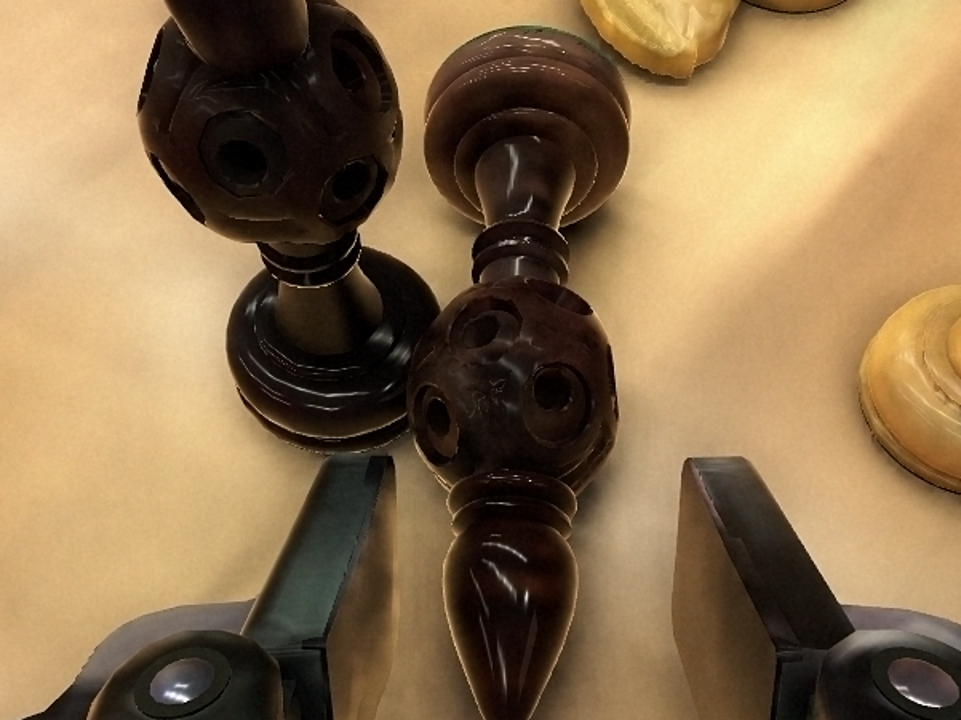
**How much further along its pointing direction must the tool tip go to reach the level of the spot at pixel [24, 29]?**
9.5 cm

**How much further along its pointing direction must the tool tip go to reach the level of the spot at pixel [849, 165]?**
7.0 cm

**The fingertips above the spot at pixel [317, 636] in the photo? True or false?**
true

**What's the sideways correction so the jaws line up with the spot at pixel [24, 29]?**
left: 9.0 cm

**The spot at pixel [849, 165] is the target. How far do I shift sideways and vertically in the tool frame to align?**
right: 5.2 cm, up: 3.0 cm

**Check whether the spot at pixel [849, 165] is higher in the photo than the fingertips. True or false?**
true

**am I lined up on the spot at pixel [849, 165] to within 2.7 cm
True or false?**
false

